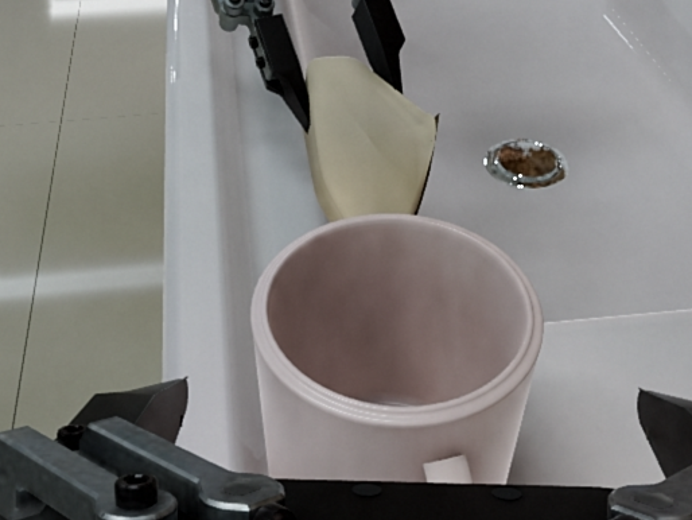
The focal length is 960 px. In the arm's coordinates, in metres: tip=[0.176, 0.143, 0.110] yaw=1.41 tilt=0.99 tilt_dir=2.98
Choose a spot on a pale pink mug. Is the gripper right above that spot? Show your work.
Pale pink mug: at (361, 334)
Spot straight below the gripper: (404, 417)
Error right in the picture ≈ -0.011 m
Error up in the picture ≈ 0.073 m
Picture right, in the arm's axes = (cos(yaw), sin(yaw)) = (cos(1.41), sin(1.41)) = (0.160, 0.987)
Picture up, in the arm's axes = (-sin(yaw), cos(yaw)) = (-0.987, 0.160)
Move = error right × picture right + error up × picture up = -0.011 × (0.160, 0.987) + 0.073 × (-0.987, 0.160) = (-0.074, 0.001) m
Target = tip + move = (0.176, 0.143) + (-0.074, 0.001) = (0.102, 0.144) m
Distance to move = √((-0.074)² + 0.001²) = 0.074 m
Lined up (within 0.02 m)? 0.074 ≥ 0.02, so no
